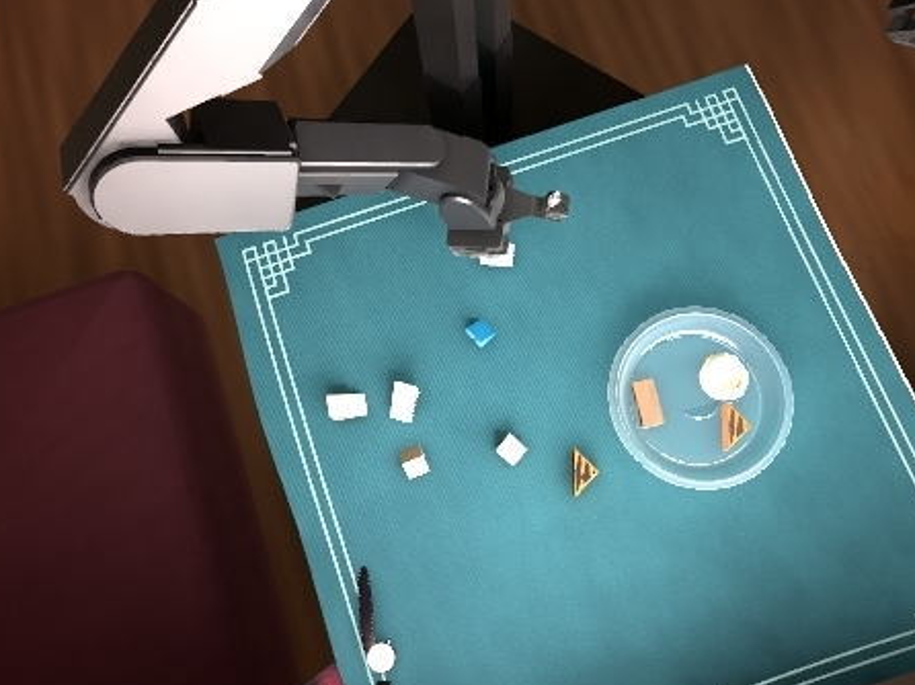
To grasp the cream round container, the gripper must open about 6.0 cm.
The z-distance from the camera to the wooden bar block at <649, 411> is 99.4 cm.
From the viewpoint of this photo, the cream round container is 100.9 cm away.
